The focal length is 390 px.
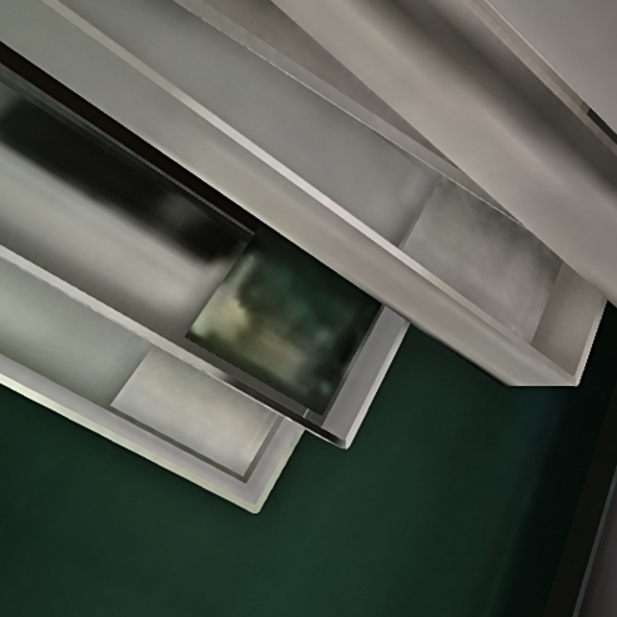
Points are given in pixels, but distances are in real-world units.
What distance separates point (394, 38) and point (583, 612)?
18.3 centimetres

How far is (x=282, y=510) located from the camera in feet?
0.453

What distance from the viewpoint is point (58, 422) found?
127mm

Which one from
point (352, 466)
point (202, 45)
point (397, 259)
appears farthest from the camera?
point (352, 466)

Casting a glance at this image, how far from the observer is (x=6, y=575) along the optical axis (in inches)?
4.60

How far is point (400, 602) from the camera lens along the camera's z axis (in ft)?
0.465

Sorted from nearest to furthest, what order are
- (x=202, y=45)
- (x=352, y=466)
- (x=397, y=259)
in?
1. (x=397, y=259)
2. (x=202, y=45)
3. (x=352, y=466)

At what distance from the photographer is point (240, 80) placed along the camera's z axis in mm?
101

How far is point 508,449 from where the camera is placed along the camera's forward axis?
166 mm

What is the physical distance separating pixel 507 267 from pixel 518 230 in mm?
12

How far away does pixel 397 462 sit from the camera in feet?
0.498

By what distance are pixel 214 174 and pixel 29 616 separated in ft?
0.443

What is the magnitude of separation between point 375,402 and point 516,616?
0.110 metres

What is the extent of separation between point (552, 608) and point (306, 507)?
110.8 cm

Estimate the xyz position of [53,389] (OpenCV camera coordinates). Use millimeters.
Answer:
(-68, 22, 111)

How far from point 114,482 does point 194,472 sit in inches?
1.54

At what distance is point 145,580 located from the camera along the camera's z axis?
0.408 feet

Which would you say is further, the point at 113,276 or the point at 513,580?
the point at 513,580

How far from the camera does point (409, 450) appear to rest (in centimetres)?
15.4

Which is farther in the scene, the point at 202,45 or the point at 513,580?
the point at 513,580

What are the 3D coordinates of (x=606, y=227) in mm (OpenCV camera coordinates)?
(58, -15, 72)

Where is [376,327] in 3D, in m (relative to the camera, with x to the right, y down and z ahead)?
(0.023, 0.007, 0.125)
